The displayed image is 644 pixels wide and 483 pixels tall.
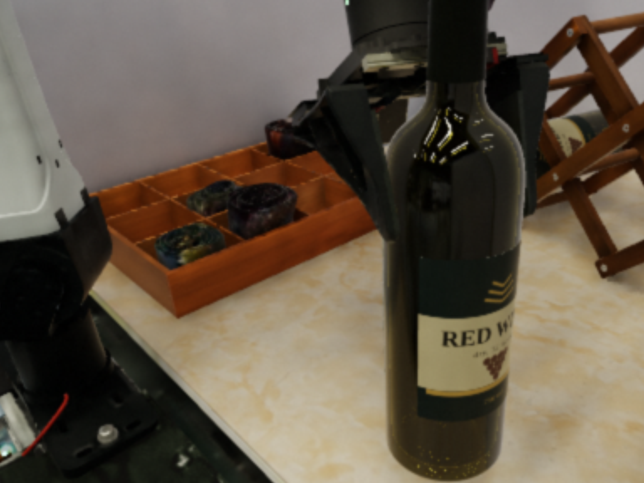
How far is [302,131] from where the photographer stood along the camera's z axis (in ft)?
1.284

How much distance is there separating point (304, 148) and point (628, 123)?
0.442m

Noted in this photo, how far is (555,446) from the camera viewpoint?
41.1cm

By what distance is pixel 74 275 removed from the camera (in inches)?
16.49

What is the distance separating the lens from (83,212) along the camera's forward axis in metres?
0.438

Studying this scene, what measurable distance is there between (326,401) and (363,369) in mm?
47

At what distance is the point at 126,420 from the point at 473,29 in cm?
35.5

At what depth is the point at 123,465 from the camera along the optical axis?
16.53 inches

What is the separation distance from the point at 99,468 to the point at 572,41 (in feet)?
1.733

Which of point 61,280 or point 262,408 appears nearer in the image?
point 61,280

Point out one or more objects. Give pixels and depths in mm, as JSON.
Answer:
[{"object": "dark wine bottle", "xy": [430, 366], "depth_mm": 326}, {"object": "brown wooden wine rack", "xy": [611, 262], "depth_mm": 580}]

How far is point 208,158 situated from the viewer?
0.876 m

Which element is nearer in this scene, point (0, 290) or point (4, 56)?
point (4, 56)

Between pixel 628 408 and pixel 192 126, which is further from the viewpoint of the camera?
pixel 192 126

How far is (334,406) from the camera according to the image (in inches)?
18.36

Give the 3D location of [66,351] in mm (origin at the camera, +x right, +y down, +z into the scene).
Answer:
(-188, 81, 460)

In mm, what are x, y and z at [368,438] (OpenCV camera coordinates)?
(33, 141, 434)

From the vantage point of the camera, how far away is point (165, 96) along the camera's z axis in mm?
809
